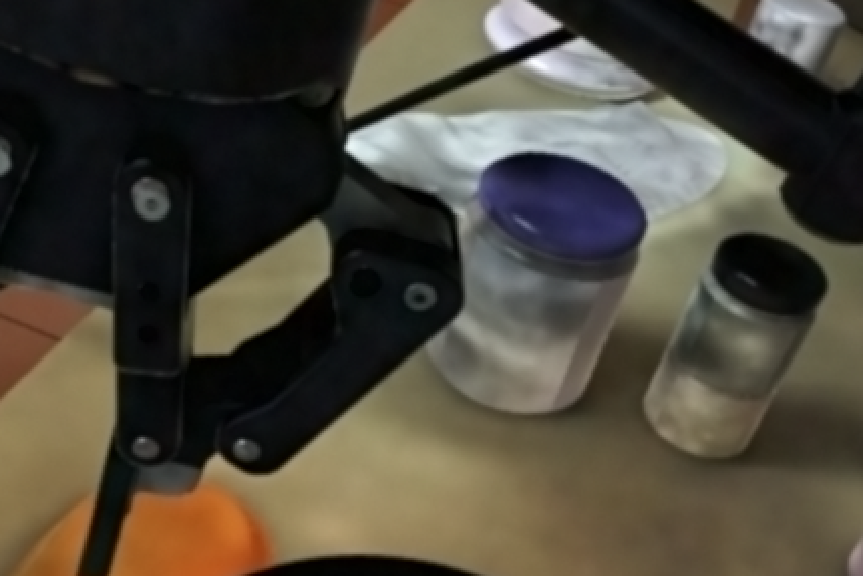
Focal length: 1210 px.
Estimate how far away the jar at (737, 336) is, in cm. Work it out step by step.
True size ≈ 10.5 cm
Endpoints: (682, 449), (786, 240)
Apparent size = √((786 - 682)² + (449 - 240)²) = 233 px
Depth = focal length × true size / apparent size = 1210 × 10.5 / 233 = 54.5 cm
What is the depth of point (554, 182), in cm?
53.2
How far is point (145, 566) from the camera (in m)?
0.43
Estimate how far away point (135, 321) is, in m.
0.20
